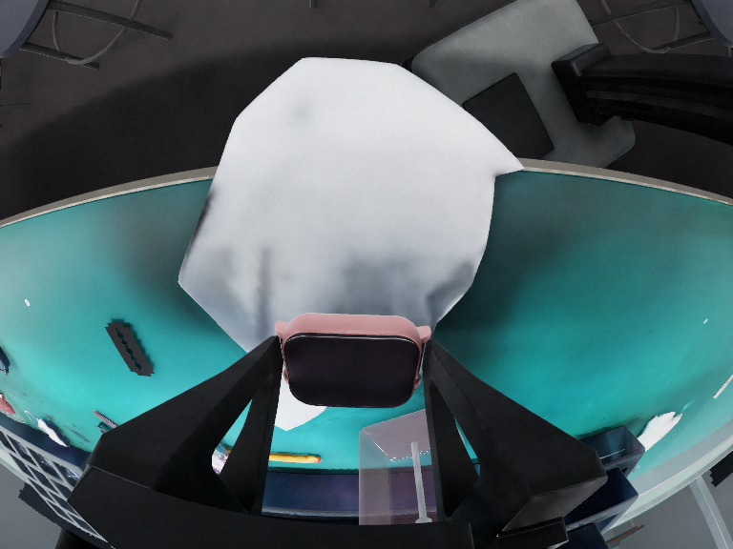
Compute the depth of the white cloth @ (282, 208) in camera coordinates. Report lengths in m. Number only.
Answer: 0.115
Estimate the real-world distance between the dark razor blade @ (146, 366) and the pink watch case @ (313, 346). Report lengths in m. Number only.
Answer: 0.137
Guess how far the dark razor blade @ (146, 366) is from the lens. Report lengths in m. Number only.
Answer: 0.160
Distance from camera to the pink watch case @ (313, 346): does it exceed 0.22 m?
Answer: No
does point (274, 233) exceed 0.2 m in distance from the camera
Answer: No
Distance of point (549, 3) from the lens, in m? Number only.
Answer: 0.444
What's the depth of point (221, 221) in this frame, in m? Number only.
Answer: 0.115
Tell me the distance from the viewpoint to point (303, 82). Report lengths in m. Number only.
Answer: 0.094
